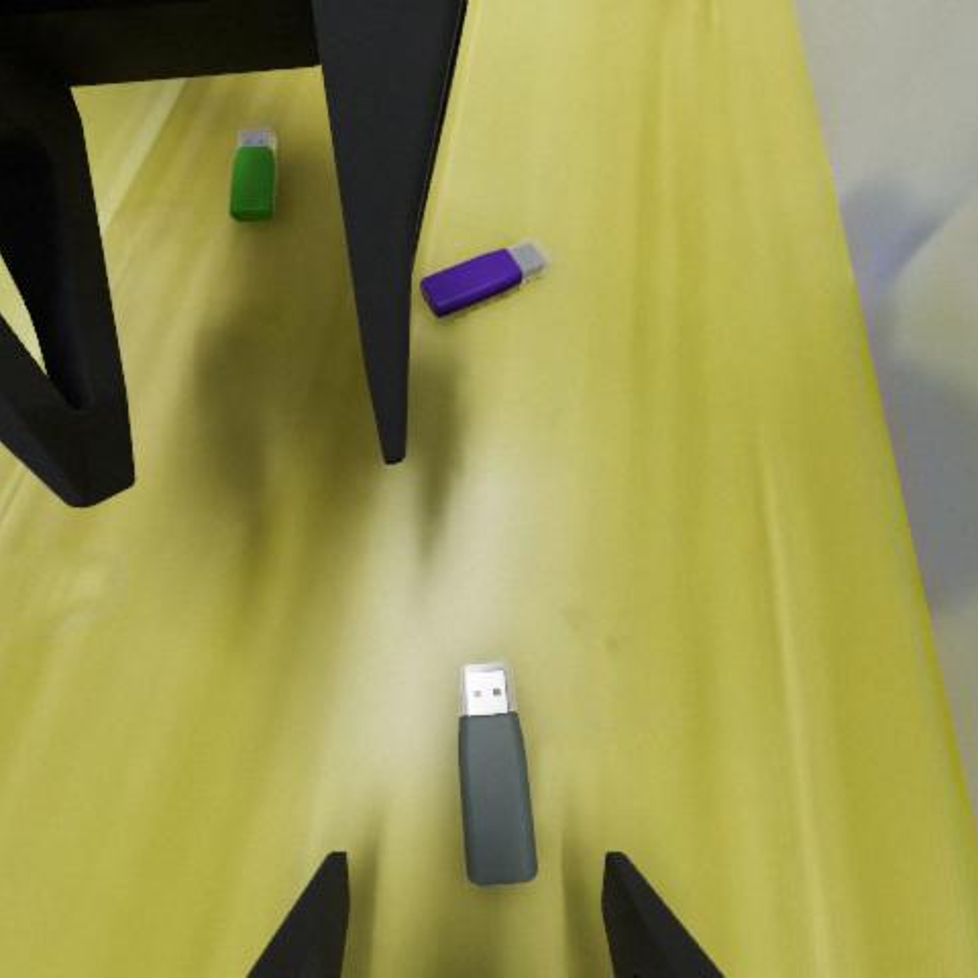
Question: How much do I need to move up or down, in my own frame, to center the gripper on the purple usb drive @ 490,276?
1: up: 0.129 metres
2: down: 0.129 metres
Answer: 1

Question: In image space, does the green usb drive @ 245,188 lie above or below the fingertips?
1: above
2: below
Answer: 1

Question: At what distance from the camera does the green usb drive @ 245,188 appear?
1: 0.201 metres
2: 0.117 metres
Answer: 1

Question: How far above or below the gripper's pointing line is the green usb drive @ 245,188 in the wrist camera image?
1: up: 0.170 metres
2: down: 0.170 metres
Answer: 1

